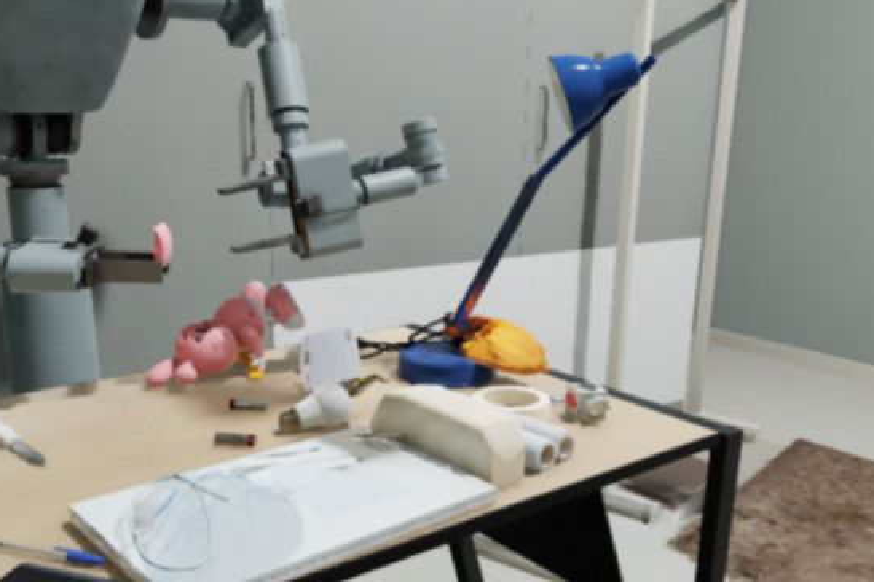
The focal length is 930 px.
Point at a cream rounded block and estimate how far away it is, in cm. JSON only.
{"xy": [479, 448], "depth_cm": 98.4}
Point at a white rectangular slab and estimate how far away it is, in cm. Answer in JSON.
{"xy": [425, 507], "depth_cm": 91.1}
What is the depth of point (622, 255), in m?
2.702
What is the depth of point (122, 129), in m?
2.052
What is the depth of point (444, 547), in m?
2.485
